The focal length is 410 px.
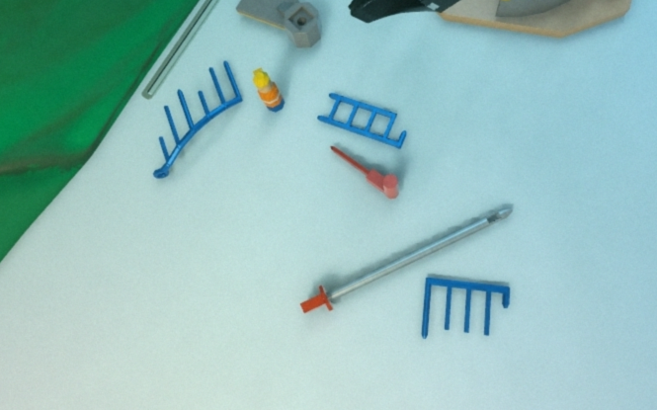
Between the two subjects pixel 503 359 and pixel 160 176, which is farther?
pixel 160 176

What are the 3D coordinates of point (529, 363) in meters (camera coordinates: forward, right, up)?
(0.383, 0.184, -0.146)

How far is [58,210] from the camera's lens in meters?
0.49

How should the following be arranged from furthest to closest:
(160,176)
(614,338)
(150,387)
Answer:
(160,176) → (150,387) → (614,338)

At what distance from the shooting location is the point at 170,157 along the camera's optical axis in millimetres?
454

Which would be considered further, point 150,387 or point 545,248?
point 150,387

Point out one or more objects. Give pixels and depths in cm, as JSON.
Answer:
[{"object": "red toy", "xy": [380, 181], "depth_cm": 42.5}, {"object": "guard rail", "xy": [378, 137], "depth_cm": 44.5}, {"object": "railing", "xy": [178, 146], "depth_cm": 45.0}, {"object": "end rail", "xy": [468, 290], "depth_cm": 39.9}]

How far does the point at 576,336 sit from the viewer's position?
0.38 m

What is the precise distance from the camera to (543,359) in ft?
1.25

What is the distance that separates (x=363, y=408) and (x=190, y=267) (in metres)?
0.23

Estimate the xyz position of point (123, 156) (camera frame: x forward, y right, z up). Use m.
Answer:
(0.494, -0.249, 0.059)

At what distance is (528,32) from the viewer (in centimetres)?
44.8

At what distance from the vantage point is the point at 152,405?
42.5 centimetres

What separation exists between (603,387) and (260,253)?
1.126 ft

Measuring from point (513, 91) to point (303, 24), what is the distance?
9.52 inches

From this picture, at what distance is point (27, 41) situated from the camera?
0.40m

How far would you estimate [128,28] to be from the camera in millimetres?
476

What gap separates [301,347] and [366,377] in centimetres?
7.0
